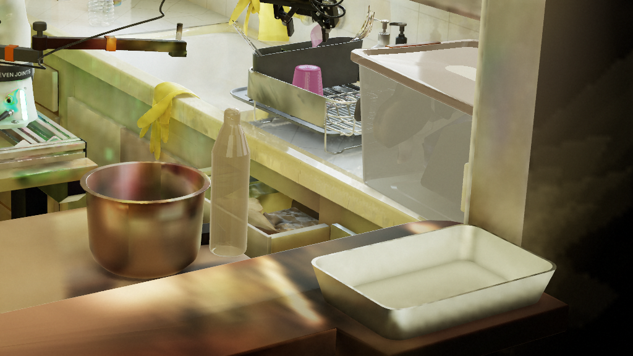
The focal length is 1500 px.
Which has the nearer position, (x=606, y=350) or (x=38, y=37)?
(x=606, y=350)

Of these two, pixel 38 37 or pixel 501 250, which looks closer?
pixel 501 250

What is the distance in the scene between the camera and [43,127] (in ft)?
11.480

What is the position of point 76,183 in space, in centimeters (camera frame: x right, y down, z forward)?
(-54.0, 1.2, 337.6)

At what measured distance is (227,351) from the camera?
6.268 feet

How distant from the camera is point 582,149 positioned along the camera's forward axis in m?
2.179

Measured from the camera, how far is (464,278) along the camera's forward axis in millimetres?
2156

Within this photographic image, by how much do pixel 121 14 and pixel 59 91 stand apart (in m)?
0.371

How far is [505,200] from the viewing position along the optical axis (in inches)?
85.76

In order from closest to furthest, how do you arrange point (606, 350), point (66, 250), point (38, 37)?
point (606, 350), point (66, 250), point (38, 37)

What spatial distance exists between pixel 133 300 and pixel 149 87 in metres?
1.602

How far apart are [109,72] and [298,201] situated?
2.708 feet

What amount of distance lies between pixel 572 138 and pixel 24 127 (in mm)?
1687

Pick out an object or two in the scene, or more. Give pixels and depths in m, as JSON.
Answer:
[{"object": "rectangular tray", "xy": [395, 288], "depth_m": 2.110}, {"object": "clear bottle", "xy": [230, 232], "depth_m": 2.560}, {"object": "dish drying rack", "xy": [309, 112], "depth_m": 3.195}, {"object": "metal pot", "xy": [135, 210], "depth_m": 2.397}, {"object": "yellow glove", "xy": [162, 117], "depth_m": 3.523}]

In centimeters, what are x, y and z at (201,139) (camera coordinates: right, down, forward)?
(-26.4, -8.9, 345.6)

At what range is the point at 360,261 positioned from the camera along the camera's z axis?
6.947 feet

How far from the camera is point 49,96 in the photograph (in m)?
4.046

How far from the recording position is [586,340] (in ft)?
7.603
